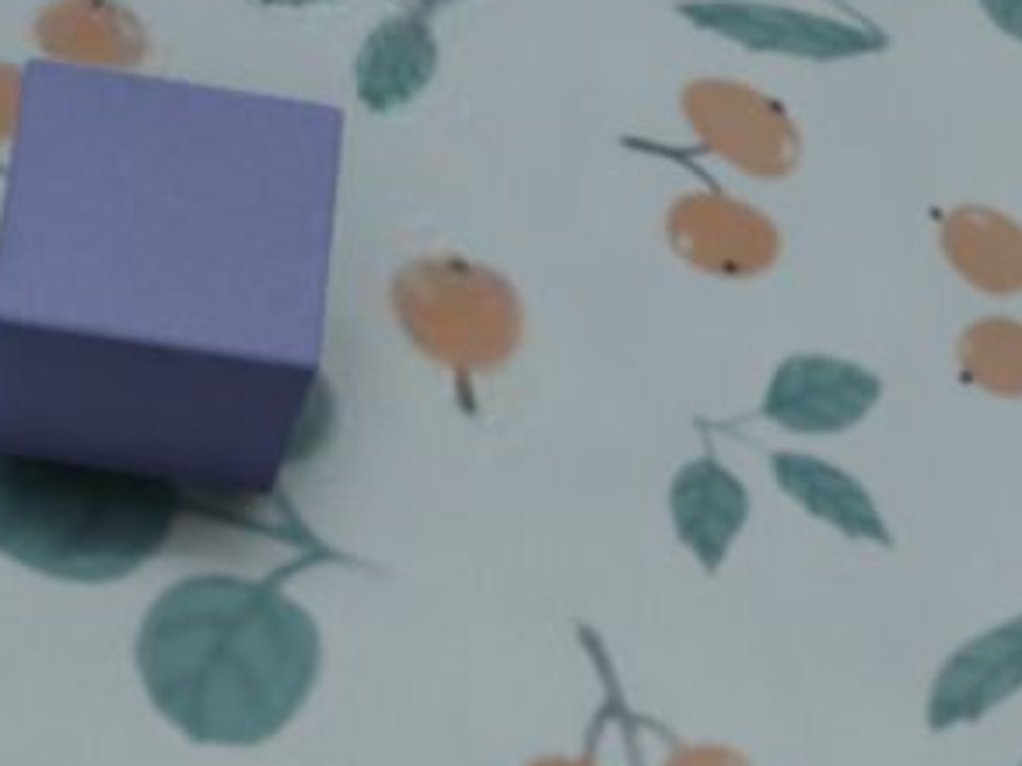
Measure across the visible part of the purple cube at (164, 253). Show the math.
Physical size: about 7.0 cm
Opposite edges: (131, 471), (192, 80)
Apparent size = sqrt((192 - 131)^2 + (471 - 80)^2) = 396 px
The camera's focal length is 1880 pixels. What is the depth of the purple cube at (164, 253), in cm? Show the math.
Depth = focal length * physical size / apparent size = 1880 * 7.0 / 396 = 33.2 cm
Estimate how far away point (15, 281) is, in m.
0.293
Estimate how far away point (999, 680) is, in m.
0.374
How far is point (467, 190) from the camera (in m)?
0.386
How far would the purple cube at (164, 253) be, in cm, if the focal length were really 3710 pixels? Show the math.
Depth = focal length * physical size / apparent size = 3710 * 7.0 / 396 = 65.6 cm
